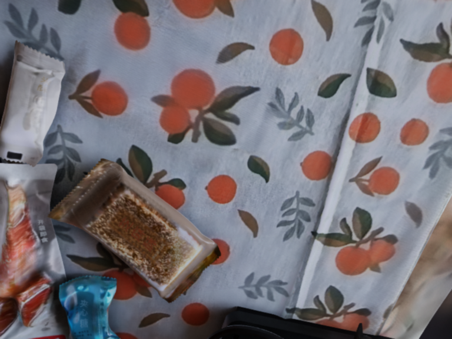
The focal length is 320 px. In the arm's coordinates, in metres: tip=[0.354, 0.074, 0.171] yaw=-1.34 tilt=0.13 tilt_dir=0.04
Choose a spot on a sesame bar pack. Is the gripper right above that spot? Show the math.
Sesame bar pack: pixel (123, 205)
Where the gripper would land: (209, 189)
Offset right in the image ≈ -0.054 m
Offset up in the image ≈ -0.005 m
Image right, in the arm's axes = (cos(yaw), sin(yaw)) = (cos(-1.34), sin(-1.34)) = (0.229, -0.973)
Image up, in the arm's axes = (-sin(yaw), cos(yaw)) = (0.973, 0.229)
Move = offset right * image right + offset up * image up = -0.054 * (0.229, -0.973) + (-0.005) * (0.973, 0.229) = (-0.017, 0.051) m
New position = tip + move = (0.354, 0.074) + (-0.017, 0.051) = (0.337, 0.125) m
Length of the move = sqrt((-0.017)^2 + 0.051^2) = 0.054 m
Lined up (within 0.02 m)? 0.054 >= 0.02, so no
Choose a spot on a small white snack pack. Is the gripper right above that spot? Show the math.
Small white snack pack: pixel (19, 145)
Where the gripper would land: (209, 189)
Offset right in the image ≈ -0.116 m
Offset up in the image ≈ 0.031 m
Image right, in the arm's axes = (cos(yaw), sin(yaw)) = (cos(-1.34), sin(-1.34)) = (0.229, -0.973)
Image up, in the arm's axes = (-sin(yaw), cos(yaw)) = (0.973, 0.229)
Move = offset right * image right + offset up * image up = -0.116 * (0.229, -0.973) + 0.031 * (0.973, 0.229) = (0.004, 0.120) m
New position = tip + move = (0.354, 0.074) + (0.004, 0.120) = (0.358, 0.194) m
Length of the move = sqrt(0.004^2 + 0.120^2) = 0.120 m
Lined up (within 0.02 m)? 0.120 >= 0.02, so no
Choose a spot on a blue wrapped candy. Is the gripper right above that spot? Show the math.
Blue wrapped candy: pixel (85, 307)
Where the gripper would land: (209, 189)
Offset right in the image ≈ -0.088 m
Offset up in the image ≈ -0.090 m
Image right, in the arm's axes = (cos(yaw), sin(yaw)) = (cos(-1.34), sin(-1.34)) = (0.229, -0.973)
Image up, in the arm's axes = (-sin(yaw), cos(yaw)) = (0.973, 0.229)
Move = offset right * image right + offset up * image up = -0.088 * (0.229, -0.973) + (-0.090) * (0.973, 0.229) = (-0.108, 0.065) m
New position = tip + move = (0.354, 0.074) + (-0.108, 0.065) = (0.246, 0.139) m
Length of the move = sqrt((-0.108)^2 + 0.065^2) = 0.126 m
Lined up (within 0.02 m)? 0.126 >= 0.02, so no
